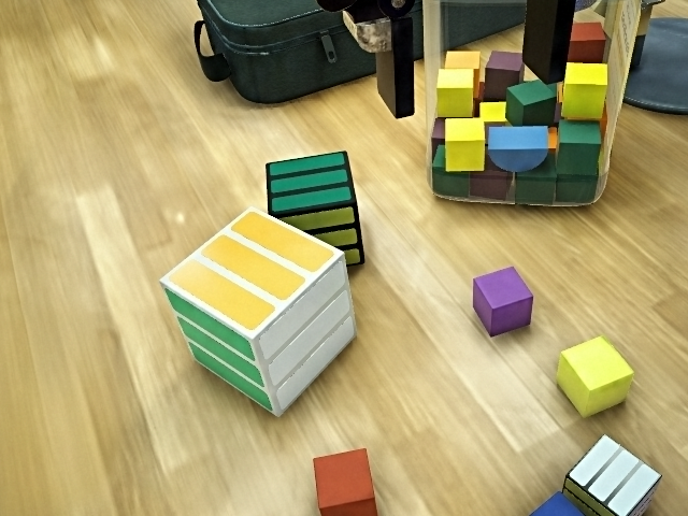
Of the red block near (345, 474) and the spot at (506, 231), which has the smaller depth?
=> red block near (345, 474)
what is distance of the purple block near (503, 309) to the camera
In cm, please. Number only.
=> 38.0
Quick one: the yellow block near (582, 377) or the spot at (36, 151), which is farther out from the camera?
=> spot at (36, 151)
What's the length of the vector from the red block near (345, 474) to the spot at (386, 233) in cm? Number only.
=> 19.0
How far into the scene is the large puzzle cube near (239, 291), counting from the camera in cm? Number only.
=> 34.8
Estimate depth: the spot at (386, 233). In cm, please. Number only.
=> 46.7
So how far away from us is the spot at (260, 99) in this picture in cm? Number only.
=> 59.2
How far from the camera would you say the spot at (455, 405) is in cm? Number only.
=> 36.7
